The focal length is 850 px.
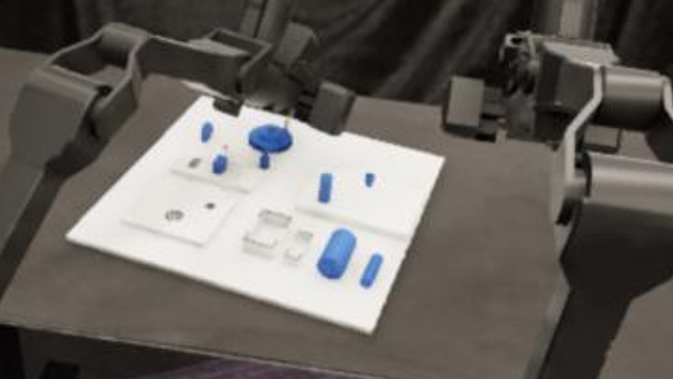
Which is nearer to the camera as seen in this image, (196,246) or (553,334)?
(553,334)

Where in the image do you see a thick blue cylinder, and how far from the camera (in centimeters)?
[345,242], 100.4 centimeters

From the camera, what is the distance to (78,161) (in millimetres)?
720

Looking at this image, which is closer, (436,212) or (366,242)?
(366,242)

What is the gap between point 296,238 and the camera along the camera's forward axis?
3.400 ft

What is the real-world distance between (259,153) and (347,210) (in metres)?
0.182

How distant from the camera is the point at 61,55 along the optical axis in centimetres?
75.5

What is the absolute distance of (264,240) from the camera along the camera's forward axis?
1.040 metres

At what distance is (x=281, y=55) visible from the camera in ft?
3.502

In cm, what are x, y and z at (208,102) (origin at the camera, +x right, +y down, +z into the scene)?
(-19.6, -13.3, 129.7)

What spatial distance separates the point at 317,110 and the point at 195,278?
26.4 centimetres

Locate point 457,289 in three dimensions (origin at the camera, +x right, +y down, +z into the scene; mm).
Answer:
(143, 119, 1017)

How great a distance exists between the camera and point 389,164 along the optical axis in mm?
1209

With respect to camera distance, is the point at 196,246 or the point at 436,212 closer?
the point at 196,246

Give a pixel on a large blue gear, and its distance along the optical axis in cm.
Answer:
(281,144), 120.5 cm

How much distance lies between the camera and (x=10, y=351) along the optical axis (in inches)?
55.12

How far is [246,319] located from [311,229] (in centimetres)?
17.7

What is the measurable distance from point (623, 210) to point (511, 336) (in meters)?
0.492

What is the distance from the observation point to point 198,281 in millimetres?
978
